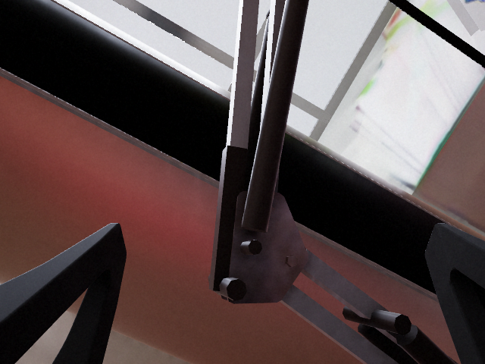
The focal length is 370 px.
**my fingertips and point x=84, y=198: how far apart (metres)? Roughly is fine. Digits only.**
0.28

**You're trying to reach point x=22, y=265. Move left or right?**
left

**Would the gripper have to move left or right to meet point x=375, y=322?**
right

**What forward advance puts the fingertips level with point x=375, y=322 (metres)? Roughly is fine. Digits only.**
0.02

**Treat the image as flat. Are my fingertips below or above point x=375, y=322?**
above

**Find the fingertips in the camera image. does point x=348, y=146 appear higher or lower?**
higher

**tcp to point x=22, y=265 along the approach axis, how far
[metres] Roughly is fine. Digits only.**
0.18

